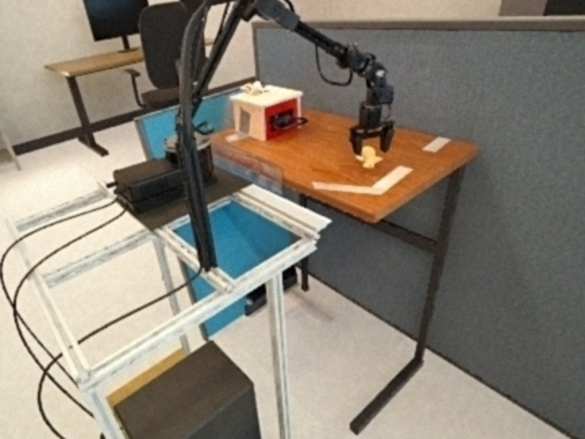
Input: 0.5 m: is the beige box located at 253,101 farther than that from the camera?
Output: yes
Input: which one is more distant the surface at 338,126 or the surface at 141,409
Output: surface at 338,126
Input: Estimate the distance between the camera and the black drawer handle located at 278,124. [metres]
Output: 1.04
Input: What's the distance to the surface at 365,224 from the camera position? [metres]
Output: 1.27
Input: How much depth separates the surface at 106,373 from the surface at 358,58? [metres]
Output: 0.32
Input: Estimate depth: the surface at 245,388. [metres]
Output: 0.78
Input: From this vantage point, how far off is the surface at 184,104? [metres]
Output: 0.43
